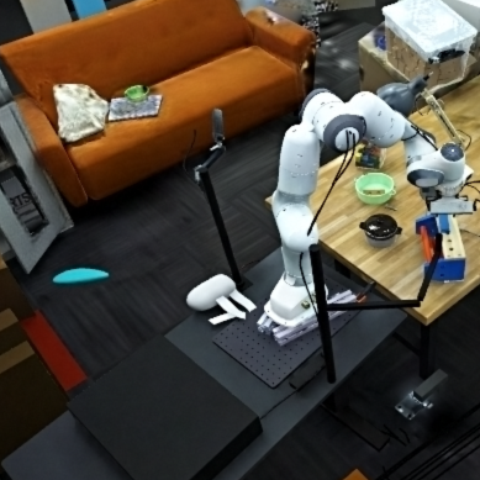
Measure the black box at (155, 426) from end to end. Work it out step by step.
Real size: about 35.7 cm
Edge pixels: (116, 464), (210, 375)
Size in pixels = sqrt((210 - 116)^2 + (464 - 375)^2) = 129 px
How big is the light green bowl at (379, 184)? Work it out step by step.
Real size: about 14.8 cm
Edge pixels: (358, 192), (393, 183)
Size in pixels = sqrt((393 - 358)^2 + (192 - 183)^2) = 36 px
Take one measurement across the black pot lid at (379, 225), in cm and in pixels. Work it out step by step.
Real size: about 12.2 cm
Edge pixels: (364, 225), (397, 225)
Size in pixels = 397 - 364 = 33 px
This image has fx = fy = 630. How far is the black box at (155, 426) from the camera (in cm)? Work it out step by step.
Distance from the camera = focal length * real size / size in pixels = 630 * 35.7 / 129 = 174.3 cm
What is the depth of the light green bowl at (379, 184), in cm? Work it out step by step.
Distance from the camera = focal length * real size / size in pixels = 630 * 14.8 / 36 = 259.0 cm
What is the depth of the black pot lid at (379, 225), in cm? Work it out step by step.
Distance from the camera = focal length * real size / size in pixels = 630 * 12.2 / 33 = 232.9 cm
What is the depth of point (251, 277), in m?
2.283
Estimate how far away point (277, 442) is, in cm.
180.7
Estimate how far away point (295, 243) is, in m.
1.777
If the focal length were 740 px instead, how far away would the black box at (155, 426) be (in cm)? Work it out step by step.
Distance from the camera = focal length * real size / size in pixels = 740 * 35.7 / 129 = 204.8 cm
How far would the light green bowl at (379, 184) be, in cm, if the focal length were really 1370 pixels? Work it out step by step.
Distance from the camera = focal length * real size / size in pixels = 1370 * 14.8 / 36 = 563.2 cm
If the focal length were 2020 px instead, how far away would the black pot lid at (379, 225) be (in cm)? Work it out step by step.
Distance from the camera = focal length * real size / size in pixels = 2020 * 12.2 / 33 = 746.8 cm
